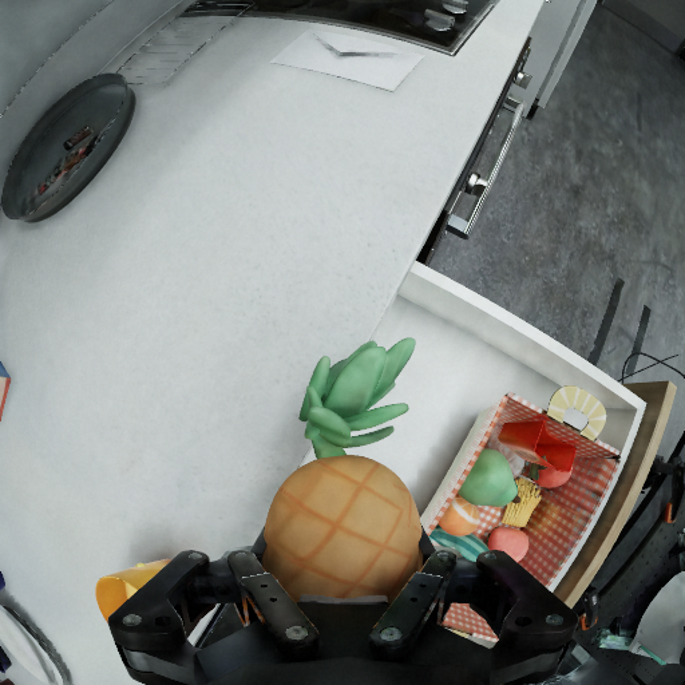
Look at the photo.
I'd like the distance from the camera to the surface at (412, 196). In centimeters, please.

The depth is 27.5 cm.

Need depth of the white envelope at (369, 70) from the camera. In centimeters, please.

Maybe 29.9 cm.

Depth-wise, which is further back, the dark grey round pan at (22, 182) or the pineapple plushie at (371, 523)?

The dark grey round pan, it's more distant.

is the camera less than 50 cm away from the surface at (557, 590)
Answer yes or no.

Yes

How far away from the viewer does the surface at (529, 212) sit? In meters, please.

I'd estimate 1.168 m.

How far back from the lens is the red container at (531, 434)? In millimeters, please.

305 mm from the camera.

